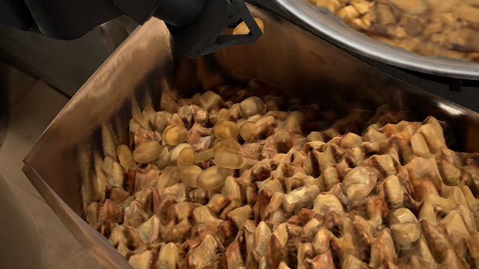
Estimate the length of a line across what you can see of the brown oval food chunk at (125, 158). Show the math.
Real size: about 3.0 cm
Endpoints: (121, 144), (129, 168)
Size in pixels = sqrt((129 - 121)^2 + (168 - 144)^2) = 25 px
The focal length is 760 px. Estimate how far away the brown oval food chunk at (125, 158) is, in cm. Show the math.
Depth = focal length * real size / size in pixels = 760 * 3.0 / 25 = 91.2 cm
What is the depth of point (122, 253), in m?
0.83
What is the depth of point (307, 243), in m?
0.68
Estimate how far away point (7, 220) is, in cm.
110.4
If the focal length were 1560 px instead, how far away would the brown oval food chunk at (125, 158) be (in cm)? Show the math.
Depth = focal length * real size / size in pixels = 1560 * 3.0 / 25 = 187.2 cm
